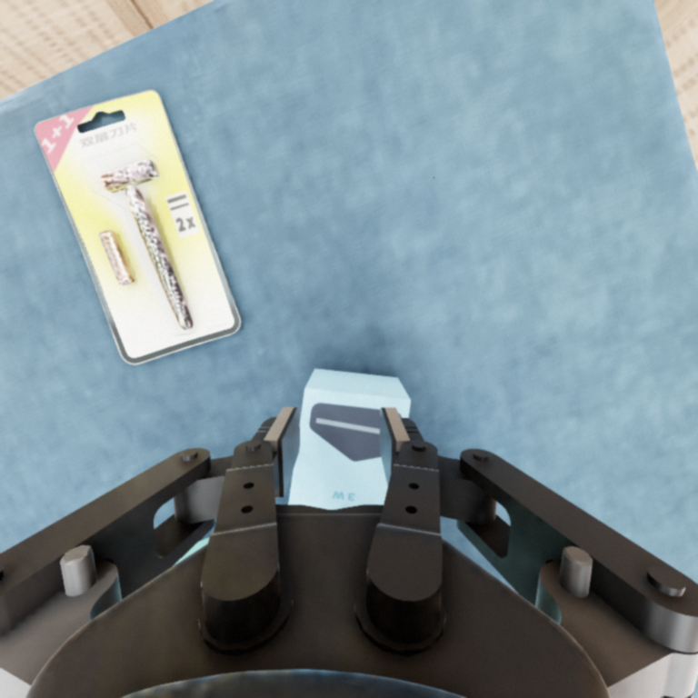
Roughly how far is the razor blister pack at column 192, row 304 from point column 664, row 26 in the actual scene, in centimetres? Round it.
73 centimetres
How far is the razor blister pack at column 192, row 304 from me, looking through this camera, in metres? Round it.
0.27 metres
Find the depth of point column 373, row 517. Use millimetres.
78 millimetres
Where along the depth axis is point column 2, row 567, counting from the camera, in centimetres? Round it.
6 centimetres
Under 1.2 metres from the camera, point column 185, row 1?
yes
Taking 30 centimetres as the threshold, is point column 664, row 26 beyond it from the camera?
yes
